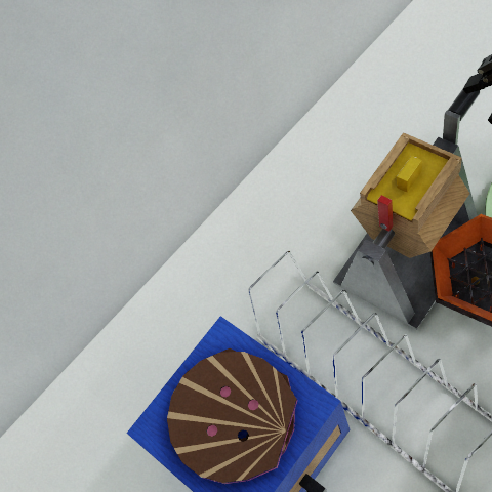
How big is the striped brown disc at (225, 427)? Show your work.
Real span ≈ 11.4 cm
Edges: (210, 479), (248, 353)
Span in pixels = √((248 − 210)² + (479 − 353)²) = 132 px
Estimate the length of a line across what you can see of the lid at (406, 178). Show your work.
Real span ≈ 4.1 cm
Edges: (389, 168), (427, 191)
Span in pixels = √((427 − 389)² + (191 − 168)²) = 44 px
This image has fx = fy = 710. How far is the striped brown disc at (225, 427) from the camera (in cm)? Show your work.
Depth = focal length × real span / span in pixels = 710 × 11.4 / 132 = 61.3 cm
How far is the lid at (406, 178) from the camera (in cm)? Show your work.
Depth = focal length × real span / span in pixels = 710 × 4.1 / 44 = 66.2 cm
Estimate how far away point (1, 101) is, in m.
0.554
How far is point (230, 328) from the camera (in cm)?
67.2
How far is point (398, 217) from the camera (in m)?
0.643
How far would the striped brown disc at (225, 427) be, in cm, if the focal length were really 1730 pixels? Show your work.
Depth = focal length × real span / span in pixels = 1730 × 11.4 / 132 = 149.4 cm
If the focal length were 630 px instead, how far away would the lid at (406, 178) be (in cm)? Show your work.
Depth = focal length × real span / span in pixels = 630 × 4.1 / 44 = 58.7 cm
